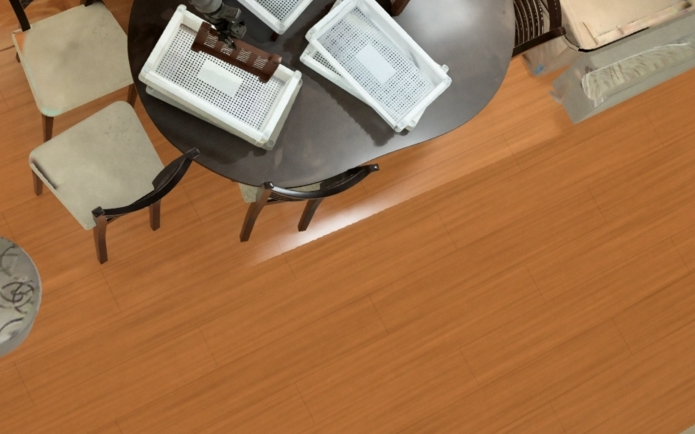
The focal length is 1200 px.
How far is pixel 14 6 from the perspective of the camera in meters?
4.443

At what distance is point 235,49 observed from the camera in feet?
13.645

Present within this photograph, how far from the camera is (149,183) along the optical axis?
463.4cm

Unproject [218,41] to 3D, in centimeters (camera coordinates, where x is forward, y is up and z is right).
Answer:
(420.7, 61.4, -45.2)

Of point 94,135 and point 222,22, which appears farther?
point 94,135

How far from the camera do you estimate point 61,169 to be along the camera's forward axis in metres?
4.560

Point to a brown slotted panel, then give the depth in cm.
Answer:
(197,42), 427.0 cm

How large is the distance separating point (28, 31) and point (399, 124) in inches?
58.72

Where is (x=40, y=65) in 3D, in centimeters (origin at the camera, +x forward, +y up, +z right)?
(463.9, 58.4, -118.8)

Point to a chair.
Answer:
(93, 158)

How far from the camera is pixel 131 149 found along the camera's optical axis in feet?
15.235

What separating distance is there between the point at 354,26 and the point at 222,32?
737 millimetres

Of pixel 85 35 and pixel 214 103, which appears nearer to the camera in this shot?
pixel 214 103

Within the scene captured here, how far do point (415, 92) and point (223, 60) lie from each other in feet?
2.546

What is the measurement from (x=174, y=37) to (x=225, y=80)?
0.241 metres

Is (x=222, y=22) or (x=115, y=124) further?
(x=115, y=124)

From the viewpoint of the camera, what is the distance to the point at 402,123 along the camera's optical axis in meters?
4.491

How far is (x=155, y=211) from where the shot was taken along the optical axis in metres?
4.882

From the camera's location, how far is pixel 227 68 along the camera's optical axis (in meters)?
4.429
